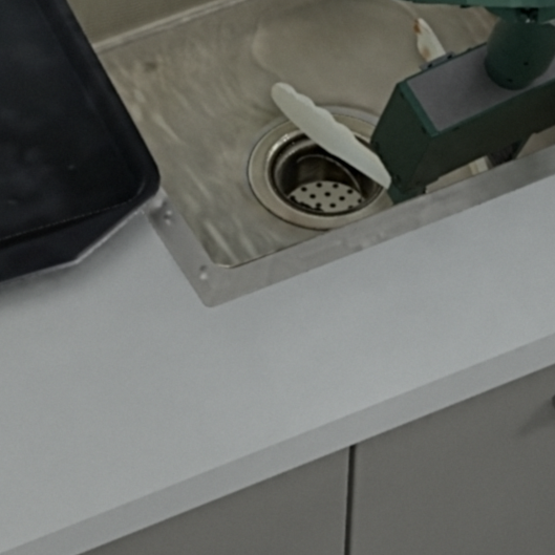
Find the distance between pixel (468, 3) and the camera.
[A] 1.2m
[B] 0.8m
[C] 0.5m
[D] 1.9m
A
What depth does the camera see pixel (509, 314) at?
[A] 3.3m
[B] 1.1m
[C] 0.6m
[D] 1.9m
D
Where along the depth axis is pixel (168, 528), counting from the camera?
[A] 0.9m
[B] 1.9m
B
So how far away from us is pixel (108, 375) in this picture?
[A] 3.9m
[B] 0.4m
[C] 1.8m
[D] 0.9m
C
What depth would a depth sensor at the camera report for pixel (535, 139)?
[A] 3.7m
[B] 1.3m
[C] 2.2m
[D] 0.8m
C
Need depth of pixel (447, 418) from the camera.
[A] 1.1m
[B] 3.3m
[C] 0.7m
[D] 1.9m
D
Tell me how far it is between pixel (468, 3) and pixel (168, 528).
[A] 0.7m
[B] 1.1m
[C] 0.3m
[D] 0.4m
A
